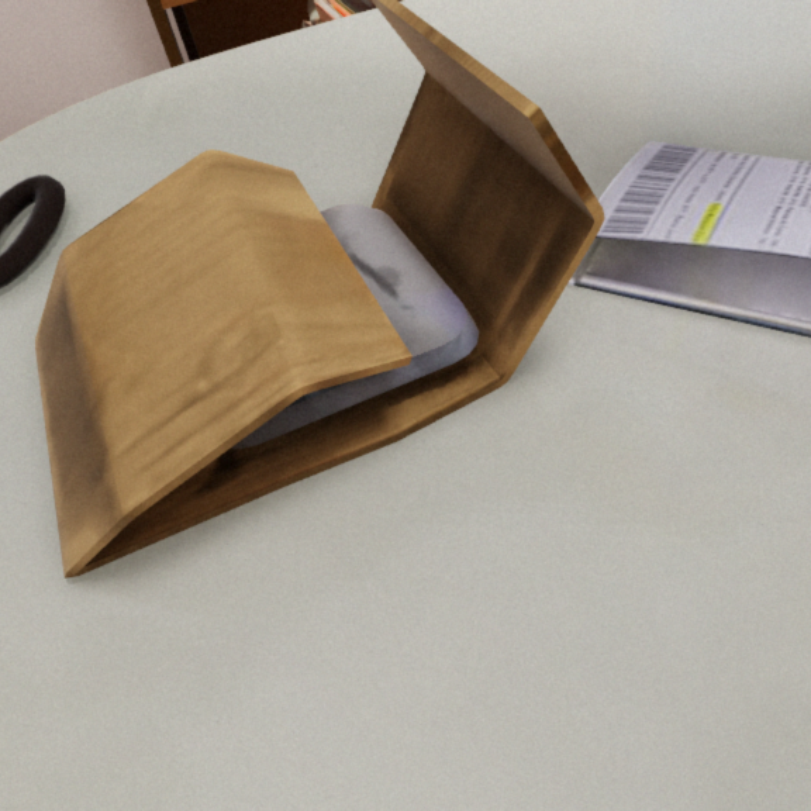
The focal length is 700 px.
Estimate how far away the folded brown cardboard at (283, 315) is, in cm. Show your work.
Real size ~ 16.4 cm
Opposite edges: (55, 500), (540, 109)
Apparent size = sqrt((540 - 55)**2 + (500 - 109)**2) = 623 px
Distance = focal length * real size / apparent size = 700 * 16.4 / 623 = 18.4 cm
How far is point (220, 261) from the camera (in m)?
0.208
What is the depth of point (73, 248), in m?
0.245
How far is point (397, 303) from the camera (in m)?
0.203
